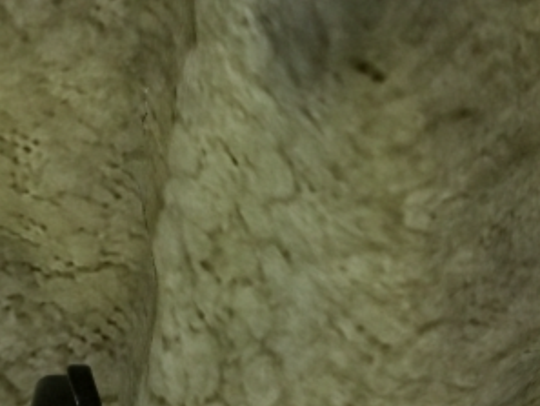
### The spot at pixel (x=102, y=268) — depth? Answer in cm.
30.1

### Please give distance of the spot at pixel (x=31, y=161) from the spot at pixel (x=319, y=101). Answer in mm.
92

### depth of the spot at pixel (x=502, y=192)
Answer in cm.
22.8

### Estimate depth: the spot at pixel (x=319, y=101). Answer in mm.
209

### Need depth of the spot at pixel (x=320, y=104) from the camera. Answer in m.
0.209

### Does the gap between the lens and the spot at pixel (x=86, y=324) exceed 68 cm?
No

